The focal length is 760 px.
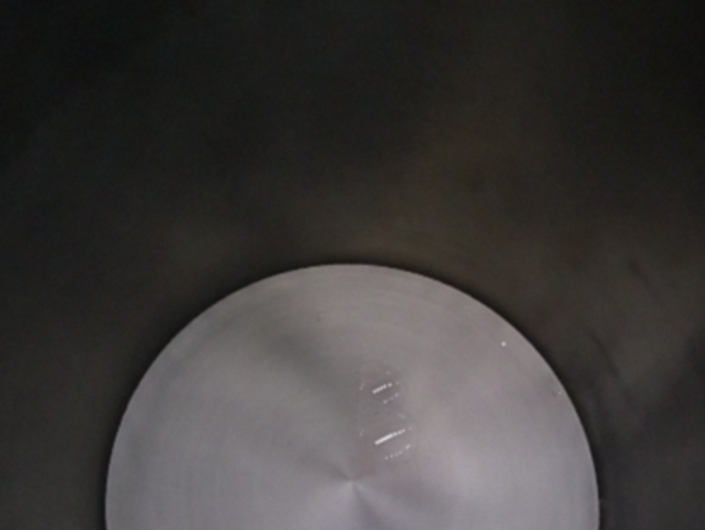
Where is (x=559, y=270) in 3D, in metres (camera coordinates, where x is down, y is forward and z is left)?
(0.001, 0.087, -0.023)

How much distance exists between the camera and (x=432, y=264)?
3.95 inches

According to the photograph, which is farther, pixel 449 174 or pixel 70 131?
pixel 449 174

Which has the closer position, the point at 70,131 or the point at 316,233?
the point at 70,131

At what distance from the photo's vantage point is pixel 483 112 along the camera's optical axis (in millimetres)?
77

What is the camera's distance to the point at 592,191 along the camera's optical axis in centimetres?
7.6

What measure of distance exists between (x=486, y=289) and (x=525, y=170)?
2.2 centimetres

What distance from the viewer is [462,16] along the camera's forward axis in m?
0.069

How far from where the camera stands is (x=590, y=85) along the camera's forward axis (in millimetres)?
68

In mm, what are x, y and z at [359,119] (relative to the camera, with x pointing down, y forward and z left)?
(-15, 81, -1)

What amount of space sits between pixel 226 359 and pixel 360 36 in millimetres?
45

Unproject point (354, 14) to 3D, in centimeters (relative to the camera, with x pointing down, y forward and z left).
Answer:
(-2.2, 6.9, 0.0)

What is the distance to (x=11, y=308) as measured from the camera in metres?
0.065

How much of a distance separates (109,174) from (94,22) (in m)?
0.016

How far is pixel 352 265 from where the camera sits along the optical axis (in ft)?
0.337

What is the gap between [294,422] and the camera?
93 mm

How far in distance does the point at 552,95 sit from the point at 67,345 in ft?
0.175

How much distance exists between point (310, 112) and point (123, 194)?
0.021 metres

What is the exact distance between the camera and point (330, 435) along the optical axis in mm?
92

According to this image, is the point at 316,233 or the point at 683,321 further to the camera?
the point at 316,233
